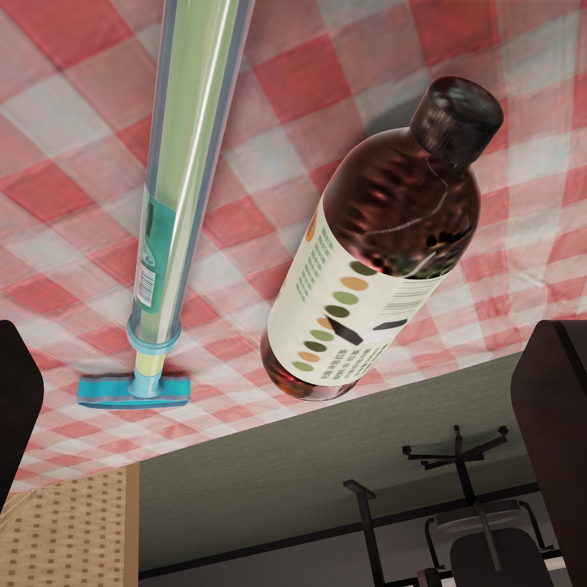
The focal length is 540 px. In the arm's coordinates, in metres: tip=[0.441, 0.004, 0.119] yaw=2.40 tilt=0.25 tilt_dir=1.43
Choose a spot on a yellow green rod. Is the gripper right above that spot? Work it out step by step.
Yellow green rod: pixel (198, 47)
Spot straight below the gripper: (230, 12)
Gap right in the picture ≈ -0.010 m
Gap up in the picture ≈ -0.009 m
Picture right, in the arm's axes = (cos(yaw), sin(yaw)) = (cos(2.40), sin(2.40)) = (-0.737, 0.675)
Picture up, in the arm's axes = (-sin(yaw), cos(yaw)) = (-0.675, -0.737)
Move = gap right · picture right + gap up · picture up = -0.010 · (-0.737, 0.675) + (-0.009) · (-0.675, -0.737) = (0.013, 0.000) m
New position = tip + move = (0.441, 0.004) + (0.013, 0.000) = (0.454, 0.004) m
Length of the move = √(0.013² + 0.000²) = 0.013 m
Lined up (within 0.02 m)? 0.013 < 0.02, so yes
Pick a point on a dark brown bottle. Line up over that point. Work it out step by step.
Dark brown bottle: pixel (354, 309)
Spot straight below the gripper: (230, 12)
Gap right in the picture ≈ 0.040 m
Gap up in the picture ≈ -0.116 m
Picture right, in the arm's axes = (cos(yaw), sin(yaw)) = (cos(2.40), sin(2.40)) = (-0.737, 0.675)
Picture up, in the arm's axes = (-sin(yaw), cos(yaw)) = (-0.675, -0.737)
Move = gap right · picture right + gap up · picture up = 0.040 · (-0.737, 0.675) + (-0.116) · (-0.675, -0.737) = (0.049, 0.112) m
New position = tip + move = (0.441, 0.004) + (0.049, 0.112) = (0.490, 0.116) m
Length of the move = √(0.049² + 0.112²) = 0.122 m
Lined up already (within 0.02 m)? 0.122 ≥ 0.02, so no
